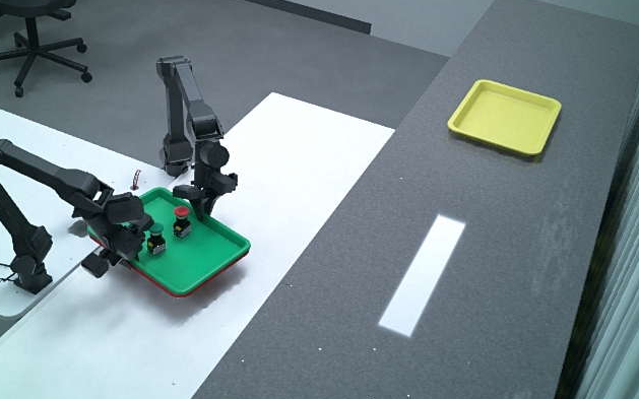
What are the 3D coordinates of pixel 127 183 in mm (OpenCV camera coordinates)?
(-560, -47, 2163)

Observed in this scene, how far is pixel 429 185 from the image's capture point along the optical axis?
211.2 cm

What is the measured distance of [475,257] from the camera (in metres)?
1.876

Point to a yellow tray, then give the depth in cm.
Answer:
(500, 118), 245.5 cm

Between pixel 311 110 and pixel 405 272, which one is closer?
pixel 405 272

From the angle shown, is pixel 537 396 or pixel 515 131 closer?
pixel 537 396

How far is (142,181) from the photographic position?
217.8cm

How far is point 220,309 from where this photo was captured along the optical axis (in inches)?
70.07

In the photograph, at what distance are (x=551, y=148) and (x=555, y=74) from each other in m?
0.548

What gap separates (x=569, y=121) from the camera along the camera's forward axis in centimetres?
248.9

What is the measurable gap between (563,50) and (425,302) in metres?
1.645

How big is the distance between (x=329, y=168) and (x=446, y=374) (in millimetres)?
906

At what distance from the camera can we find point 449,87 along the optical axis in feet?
8.537

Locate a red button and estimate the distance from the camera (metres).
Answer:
[181, 212], 1.830 metres

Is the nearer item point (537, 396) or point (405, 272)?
point (537, 396)

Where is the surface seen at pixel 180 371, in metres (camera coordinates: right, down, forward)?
(-0.304, 0.375, 1.620)

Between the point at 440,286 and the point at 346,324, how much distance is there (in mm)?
270

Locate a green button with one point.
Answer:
(156, 247)

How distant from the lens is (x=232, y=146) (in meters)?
2.347

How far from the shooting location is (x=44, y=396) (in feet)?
5.036
